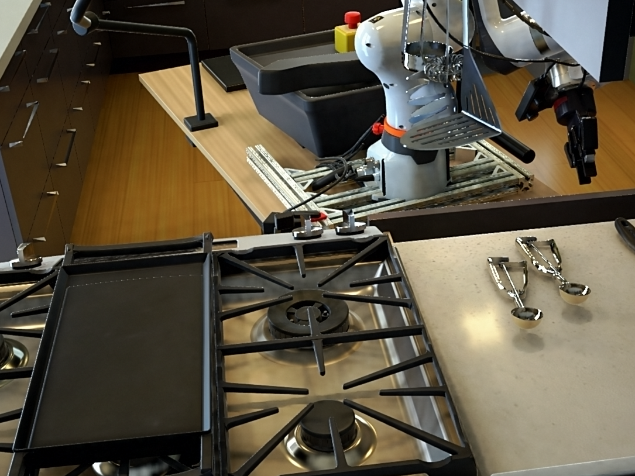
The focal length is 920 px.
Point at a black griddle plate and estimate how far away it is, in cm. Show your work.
Location: (140, 377)
Edges: (33, 369), (211, 367)
Apparent span = sqrt((211 - 33)^2 + (369 - 367)^2) = 178 px
Actual span ≈ 22.0 cm
Depth = focal length * actual span / apparent span = 920 * 22.0 / 178 = 113.7 cm
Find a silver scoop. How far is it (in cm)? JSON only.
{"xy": [582, 291], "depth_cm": 130.3}
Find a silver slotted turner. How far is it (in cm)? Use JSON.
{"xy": [467, 83], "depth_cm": 85.7}
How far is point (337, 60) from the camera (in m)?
2.004
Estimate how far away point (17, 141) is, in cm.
259.9
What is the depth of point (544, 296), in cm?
133.8
